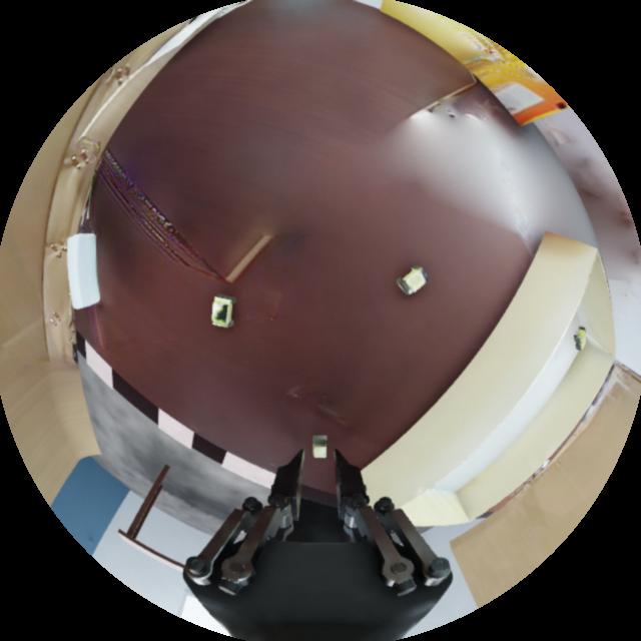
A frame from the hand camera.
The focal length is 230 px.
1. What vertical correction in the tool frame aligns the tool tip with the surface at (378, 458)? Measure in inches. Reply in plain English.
The gripper's vertical error to the surface at (378, 458), expressed in its own frame, is 0.7 inches down.
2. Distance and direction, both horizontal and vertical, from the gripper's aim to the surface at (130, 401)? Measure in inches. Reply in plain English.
The sideways and vertical offset from the gripper's axis to the surface at (130, 401) is 7.2 inches to the left and 0.7 inches up.
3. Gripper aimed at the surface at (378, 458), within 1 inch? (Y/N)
N
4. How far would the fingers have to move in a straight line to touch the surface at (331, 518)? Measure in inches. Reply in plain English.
Measured at the fingertips, my distance to the surface at (331, 518) is 8.9 inches.
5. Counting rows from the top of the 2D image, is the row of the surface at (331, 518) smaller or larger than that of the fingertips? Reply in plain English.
The row number is larger for the surface at (331, 518).
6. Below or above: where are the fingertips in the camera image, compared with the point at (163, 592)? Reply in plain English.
In the camera image, the fingertips are above the point at (163, 592).
